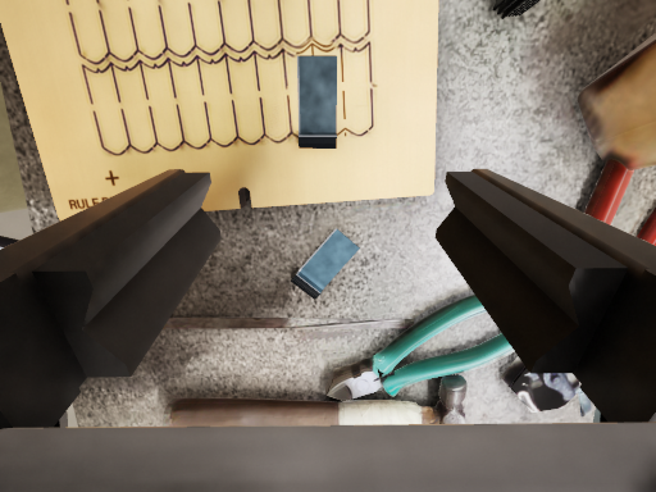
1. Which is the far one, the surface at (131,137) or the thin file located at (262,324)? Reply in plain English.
The thin file located at (262,324) is the farther one.
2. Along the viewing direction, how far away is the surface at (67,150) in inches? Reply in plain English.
It's about 7.8in away.
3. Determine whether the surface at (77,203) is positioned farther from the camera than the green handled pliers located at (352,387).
No.
